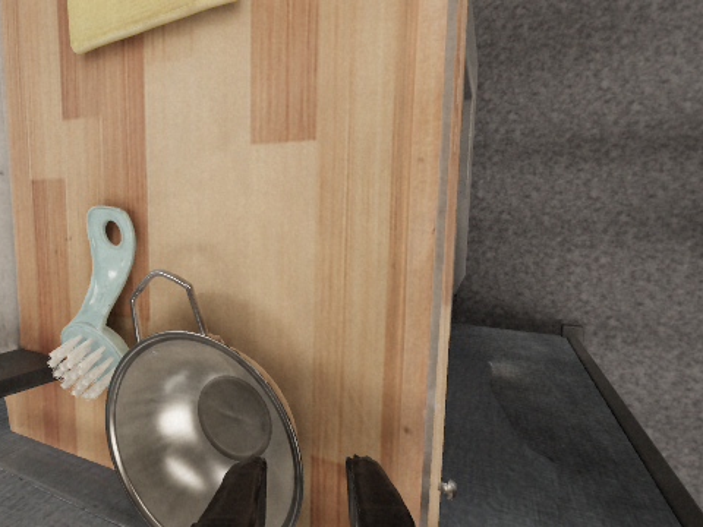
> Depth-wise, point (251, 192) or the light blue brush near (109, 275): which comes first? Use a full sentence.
Looking at point (251, 192) and the light blue brush near (109, 275), what sits nearer the lens is point (251, 192).
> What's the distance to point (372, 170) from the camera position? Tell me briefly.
Measured from the camera, point (372, 170) is 156 mm away.
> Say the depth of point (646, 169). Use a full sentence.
From where the picture was taken, point (646, 169) is about 644 mm away.
